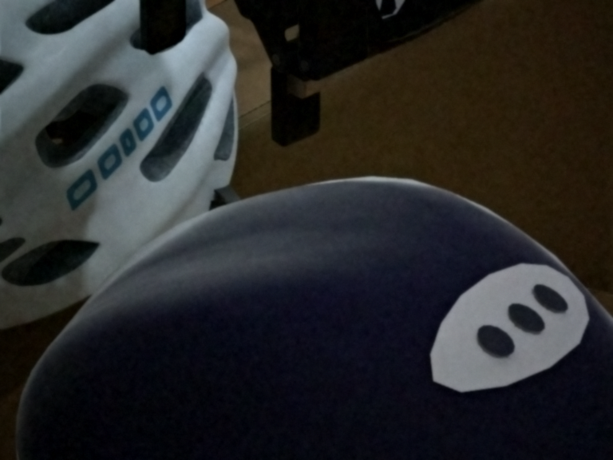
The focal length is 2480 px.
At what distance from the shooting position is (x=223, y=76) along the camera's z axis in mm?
1202

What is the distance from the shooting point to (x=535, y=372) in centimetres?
58.0

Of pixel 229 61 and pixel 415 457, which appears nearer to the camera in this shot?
pixel 415 457

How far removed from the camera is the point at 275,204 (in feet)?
2.08

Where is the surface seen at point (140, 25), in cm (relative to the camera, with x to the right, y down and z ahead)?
(-7.2, -8.9, 107.7)

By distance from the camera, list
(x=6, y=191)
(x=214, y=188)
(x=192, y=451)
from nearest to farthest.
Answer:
(x=192, y=451) → (x=6, y=191) → (x=214, y=188)

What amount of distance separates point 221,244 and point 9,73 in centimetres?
53.5

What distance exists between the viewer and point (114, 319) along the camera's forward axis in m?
0.57

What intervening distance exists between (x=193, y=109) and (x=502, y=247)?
1.920 ft

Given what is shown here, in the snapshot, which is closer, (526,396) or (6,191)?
(526,396)

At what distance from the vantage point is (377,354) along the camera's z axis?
0.56 meters

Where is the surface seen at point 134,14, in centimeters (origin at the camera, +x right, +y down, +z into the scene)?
(-8.0, -10.1, 116.1)

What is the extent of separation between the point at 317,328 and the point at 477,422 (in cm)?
4.3

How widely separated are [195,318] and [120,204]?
58.8 cm

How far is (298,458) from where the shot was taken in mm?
548

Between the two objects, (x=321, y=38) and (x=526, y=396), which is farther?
(x=321, y=38)

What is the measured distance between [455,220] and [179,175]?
21.72 inches

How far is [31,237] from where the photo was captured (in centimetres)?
112.2

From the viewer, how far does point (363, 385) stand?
1.817 feet

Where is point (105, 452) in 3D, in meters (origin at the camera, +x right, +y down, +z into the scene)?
(-0.045, 0.049, 0.552)

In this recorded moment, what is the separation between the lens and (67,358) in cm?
57.1

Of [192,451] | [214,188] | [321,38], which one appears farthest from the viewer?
[214,188]

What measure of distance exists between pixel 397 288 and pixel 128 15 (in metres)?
0.60
